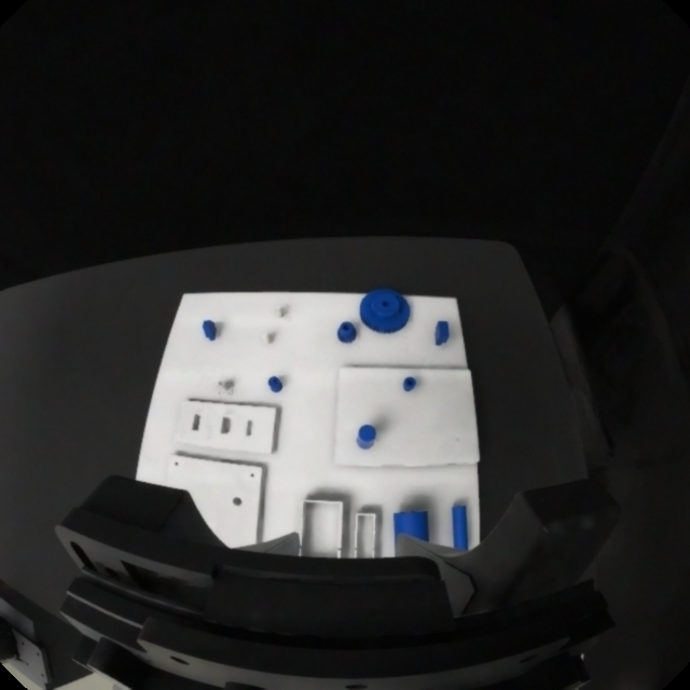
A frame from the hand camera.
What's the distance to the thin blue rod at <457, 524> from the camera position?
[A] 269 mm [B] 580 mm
A
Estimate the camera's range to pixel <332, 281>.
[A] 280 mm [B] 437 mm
B
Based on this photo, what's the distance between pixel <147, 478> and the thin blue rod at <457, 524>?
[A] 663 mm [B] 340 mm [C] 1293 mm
B
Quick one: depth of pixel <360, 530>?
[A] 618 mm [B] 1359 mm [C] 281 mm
C
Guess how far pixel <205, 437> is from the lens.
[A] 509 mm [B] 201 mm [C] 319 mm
C
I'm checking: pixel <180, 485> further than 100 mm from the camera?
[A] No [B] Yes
B
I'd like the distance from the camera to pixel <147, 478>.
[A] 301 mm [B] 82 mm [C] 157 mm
A
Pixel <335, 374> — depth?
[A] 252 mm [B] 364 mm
B
